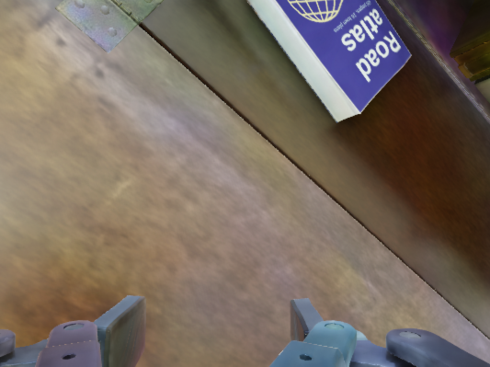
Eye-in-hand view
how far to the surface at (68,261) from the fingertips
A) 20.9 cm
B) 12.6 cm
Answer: B
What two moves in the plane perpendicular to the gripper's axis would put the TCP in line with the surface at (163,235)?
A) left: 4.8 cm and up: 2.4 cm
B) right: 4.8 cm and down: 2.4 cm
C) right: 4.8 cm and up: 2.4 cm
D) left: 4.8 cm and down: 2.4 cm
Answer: A
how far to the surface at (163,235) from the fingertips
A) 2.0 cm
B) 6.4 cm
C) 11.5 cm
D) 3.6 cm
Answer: C
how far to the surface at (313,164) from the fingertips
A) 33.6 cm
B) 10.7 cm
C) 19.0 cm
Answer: C
